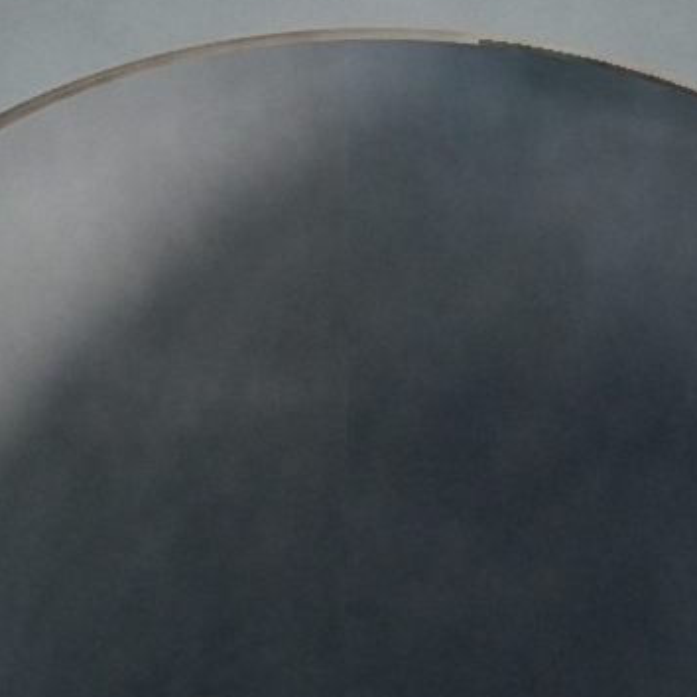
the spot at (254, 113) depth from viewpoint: 58 mm.
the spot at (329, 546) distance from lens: 90 mm.
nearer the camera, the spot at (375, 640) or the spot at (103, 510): The spot at (103, 510).
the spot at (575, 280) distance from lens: 64 mm.
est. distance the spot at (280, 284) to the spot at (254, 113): 14 mm.
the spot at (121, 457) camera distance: 69 mm.
